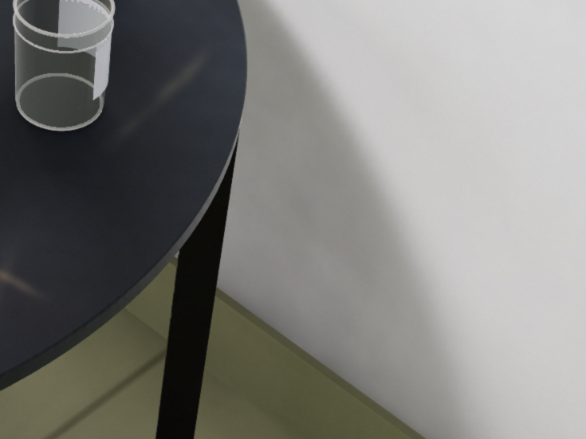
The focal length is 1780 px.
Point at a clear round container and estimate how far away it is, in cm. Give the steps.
Pixel: (48, 33)
Endpoints: (15, 52), (110, 52)
Size in the image = 110 - 15 = 95 px
True size ≈ 4.6 cm
Depth = focal length · true size / size in the image = 1780 · 4.6 / 95 = 86.2 cm
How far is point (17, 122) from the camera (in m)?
0.894
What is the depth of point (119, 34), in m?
0.953
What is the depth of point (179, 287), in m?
1.040
